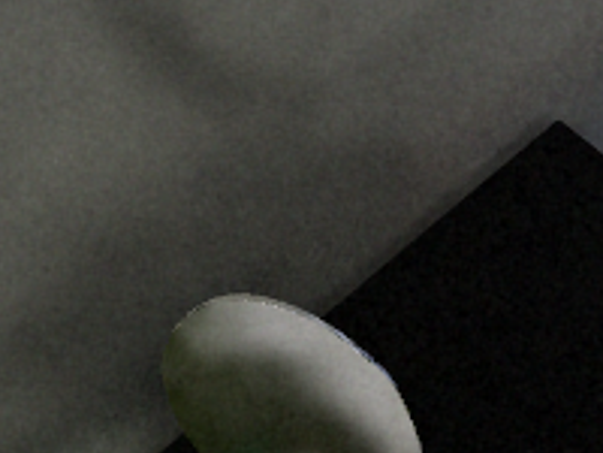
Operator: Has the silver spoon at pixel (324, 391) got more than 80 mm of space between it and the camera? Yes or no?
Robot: Yes.
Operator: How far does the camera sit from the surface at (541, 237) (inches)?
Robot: 10.8
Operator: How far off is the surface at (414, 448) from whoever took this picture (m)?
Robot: 0.122
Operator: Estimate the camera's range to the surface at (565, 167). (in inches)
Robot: 11.2
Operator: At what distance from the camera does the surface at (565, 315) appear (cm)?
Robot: 26.3
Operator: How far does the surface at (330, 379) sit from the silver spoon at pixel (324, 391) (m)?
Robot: 0.005
